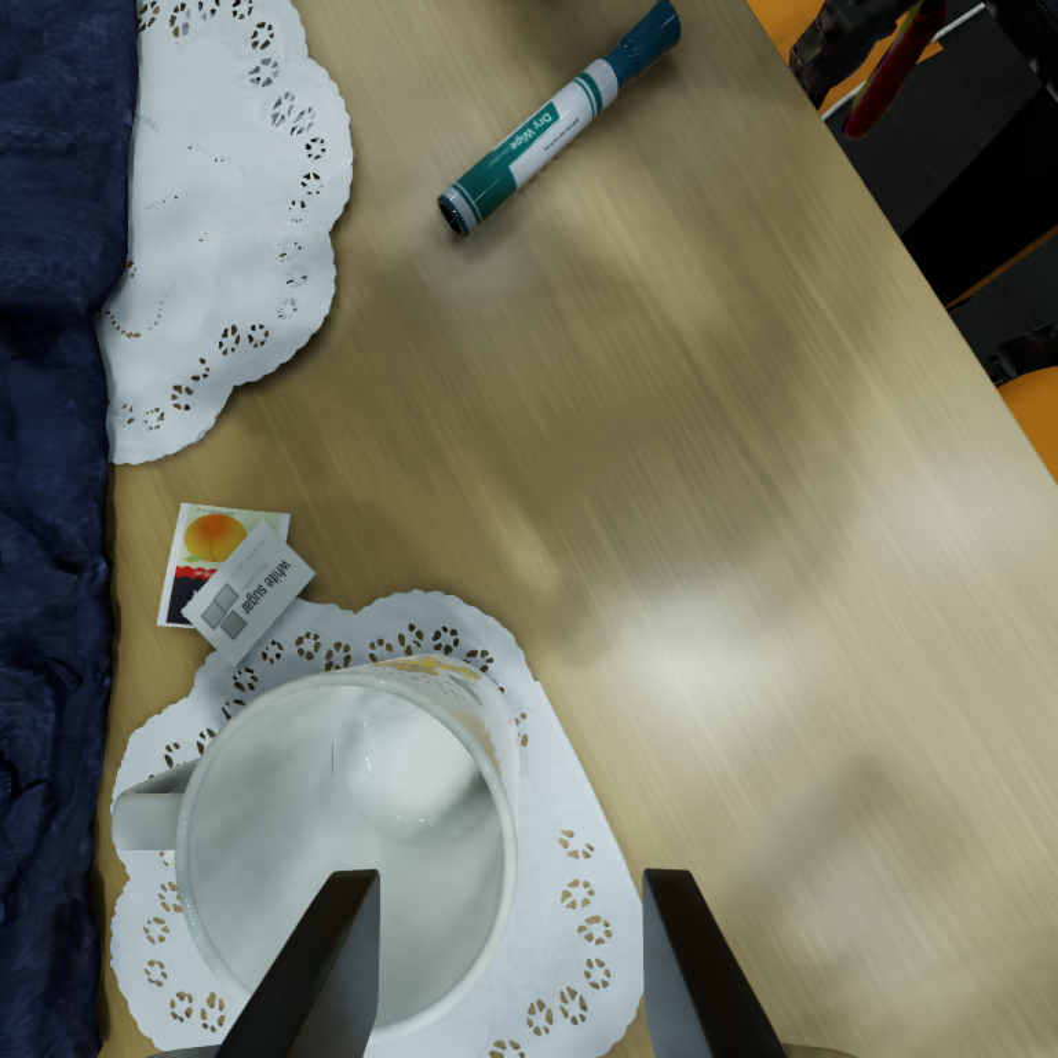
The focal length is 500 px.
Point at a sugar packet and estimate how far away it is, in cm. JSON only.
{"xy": [234, 599], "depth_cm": 22.9}
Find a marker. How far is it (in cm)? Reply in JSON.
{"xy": [467, 207], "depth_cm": 22.1}
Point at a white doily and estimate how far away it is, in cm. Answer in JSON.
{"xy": [201, 68], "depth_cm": 25.4}
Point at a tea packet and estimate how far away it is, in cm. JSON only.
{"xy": [197, 553], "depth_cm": 23.6}
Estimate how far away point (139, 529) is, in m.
0.24
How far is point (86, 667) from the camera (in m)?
0.23
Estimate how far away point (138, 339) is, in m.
0.25
